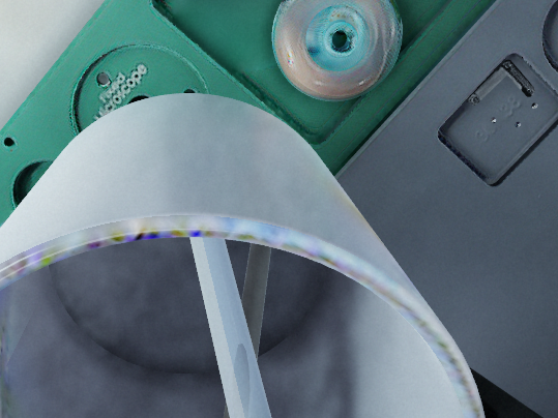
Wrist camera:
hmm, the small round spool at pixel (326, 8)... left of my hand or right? right
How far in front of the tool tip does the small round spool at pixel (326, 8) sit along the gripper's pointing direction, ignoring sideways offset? 12.2 cm
